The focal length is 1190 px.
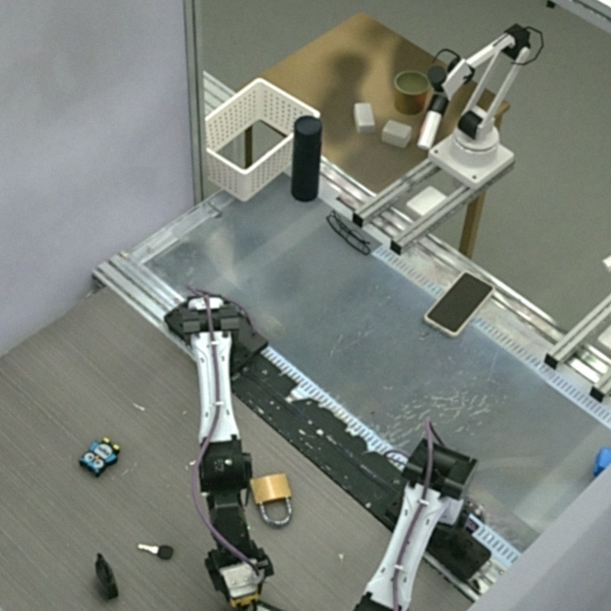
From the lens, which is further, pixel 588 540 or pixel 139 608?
pixel 139 608

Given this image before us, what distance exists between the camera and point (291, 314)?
2462mm

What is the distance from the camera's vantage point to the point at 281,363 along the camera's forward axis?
238.2cm

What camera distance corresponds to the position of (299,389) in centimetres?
234.2

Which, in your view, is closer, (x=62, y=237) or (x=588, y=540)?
(x=588, y=540)

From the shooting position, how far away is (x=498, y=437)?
2.287m

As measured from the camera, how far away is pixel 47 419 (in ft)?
7.479

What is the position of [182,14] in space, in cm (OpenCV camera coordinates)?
(-23.2, -55.1, 227.3)

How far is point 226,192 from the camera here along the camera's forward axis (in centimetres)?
267.8

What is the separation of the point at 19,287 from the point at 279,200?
0.621 meters

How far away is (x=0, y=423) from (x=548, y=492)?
1.041 meters

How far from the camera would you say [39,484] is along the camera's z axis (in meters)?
2.189

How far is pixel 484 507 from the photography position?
218.8 centimetres

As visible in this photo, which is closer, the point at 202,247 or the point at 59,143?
the point at 59,143

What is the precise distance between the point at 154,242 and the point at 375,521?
0.808 meters

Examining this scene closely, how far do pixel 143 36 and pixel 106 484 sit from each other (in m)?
0.831

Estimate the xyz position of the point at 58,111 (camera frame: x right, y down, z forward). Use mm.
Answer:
(-448, -351, 2169)

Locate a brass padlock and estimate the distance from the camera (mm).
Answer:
(279,492), 2177 mm
